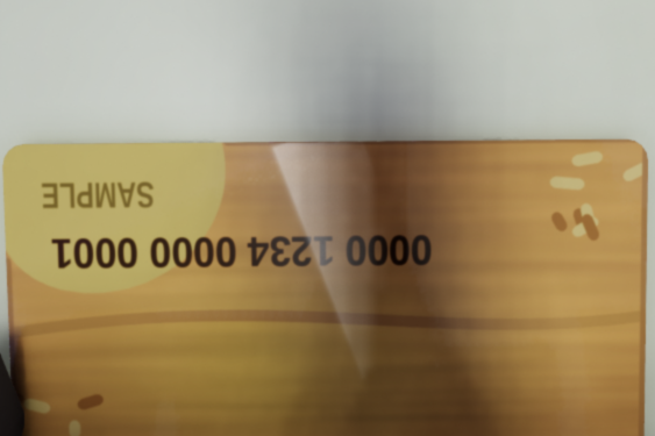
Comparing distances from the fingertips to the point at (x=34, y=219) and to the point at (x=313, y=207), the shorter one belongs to the point at (x=313, y=207).
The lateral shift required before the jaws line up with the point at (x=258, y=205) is 2cm left.
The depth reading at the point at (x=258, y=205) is 10cm.
